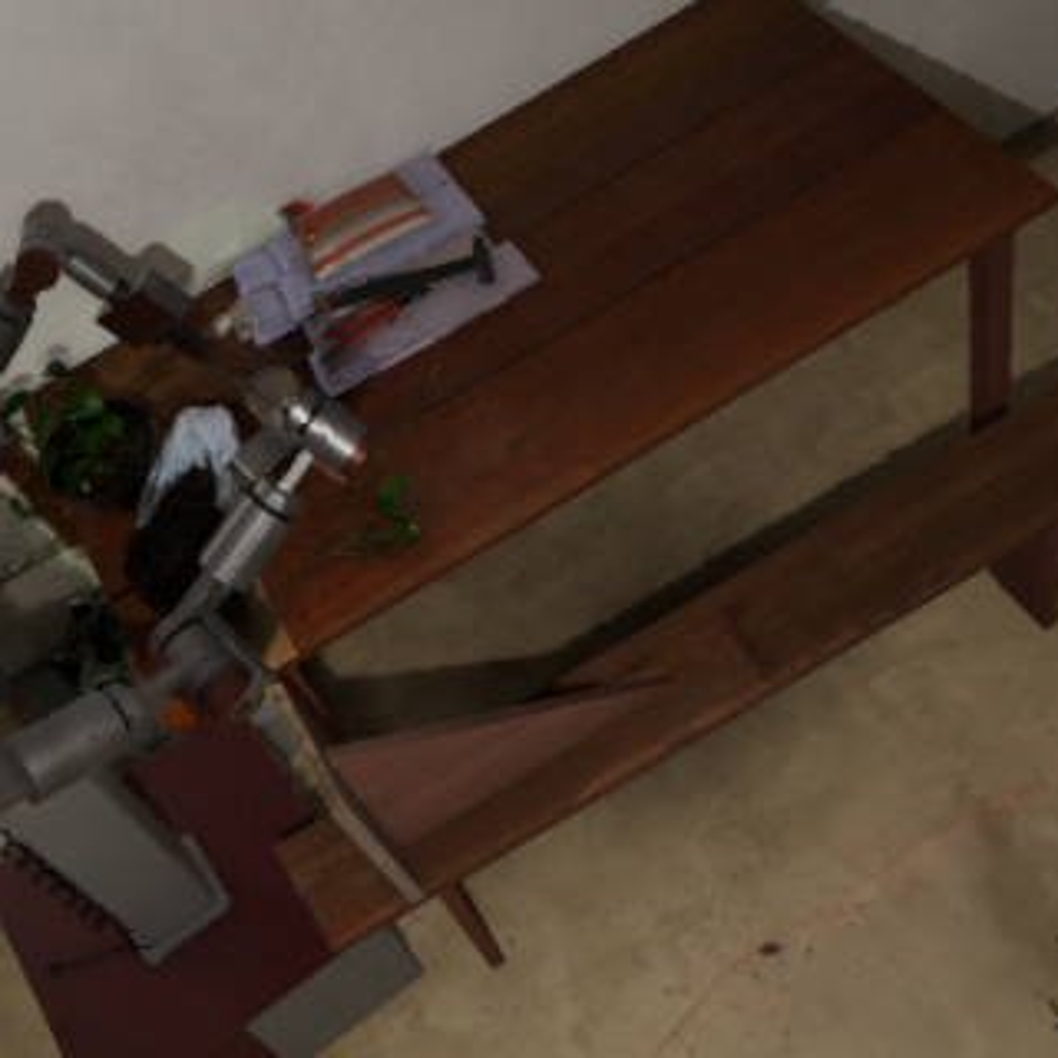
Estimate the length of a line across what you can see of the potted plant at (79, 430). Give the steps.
Real size ≈ 17.9 cm
Opposite edges: (56, 492), (94, 390)
Size in the image = √((94 − 56)² + (492 − 390)²) = 109 px
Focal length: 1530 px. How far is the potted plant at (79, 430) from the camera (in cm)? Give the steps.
Distance = focal length × real size / size in the image = 1530 × 17.9 / 109 = 251.3 cm
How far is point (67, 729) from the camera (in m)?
1.740
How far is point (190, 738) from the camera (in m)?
2.905
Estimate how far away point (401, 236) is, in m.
2.707
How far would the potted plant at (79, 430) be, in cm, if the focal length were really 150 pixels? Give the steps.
Distance = focal length × real size / size in the image = 150 × 17.9 / 109 = 24.6 cm
